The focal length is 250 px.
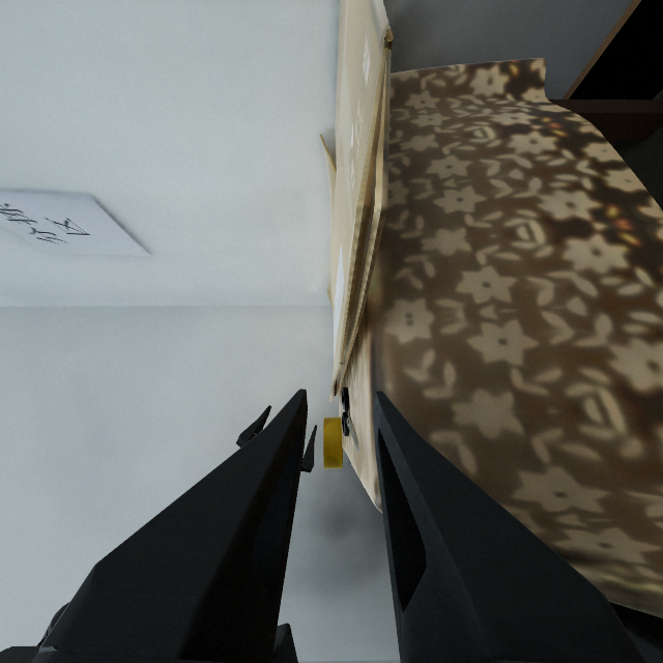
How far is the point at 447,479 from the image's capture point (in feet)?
0.179

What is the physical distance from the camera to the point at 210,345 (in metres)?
0.949

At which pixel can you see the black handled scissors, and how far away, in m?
(346, 406), 0.326 m

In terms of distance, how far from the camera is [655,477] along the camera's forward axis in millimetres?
123

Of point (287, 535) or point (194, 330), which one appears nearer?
point (287, 535)

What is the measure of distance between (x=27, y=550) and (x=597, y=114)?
1627mm

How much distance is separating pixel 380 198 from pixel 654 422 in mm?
201

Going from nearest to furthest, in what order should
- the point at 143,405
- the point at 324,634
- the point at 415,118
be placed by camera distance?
1. the point at 415,118
2. the point at 324,634
3. the point at 143,405

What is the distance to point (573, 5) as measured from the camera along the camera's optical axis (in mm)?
288

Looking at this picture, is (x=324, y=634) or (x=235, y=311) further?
(x=235, y=311)

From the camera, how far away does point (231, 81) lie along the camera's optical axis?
350mm

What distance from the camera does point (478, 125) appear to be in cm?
25.9

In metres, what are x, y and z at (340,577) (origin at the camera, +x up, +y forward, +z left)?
(-0.710, 0.709, -0.025)

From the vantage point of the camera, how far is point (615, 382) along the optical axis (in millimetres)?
149

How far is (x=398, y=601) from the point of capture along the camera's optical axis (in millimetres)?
69

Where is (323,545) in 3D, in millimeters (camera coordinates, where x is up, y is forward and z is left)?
(-640, 734, 23)

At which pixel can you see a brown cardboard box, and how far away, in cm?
[355,243], 9.3 cm

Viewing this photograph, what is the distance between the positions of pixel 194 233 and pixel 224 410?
0.581 metres

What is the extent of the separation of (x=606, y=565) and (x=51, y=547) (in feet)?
4.125
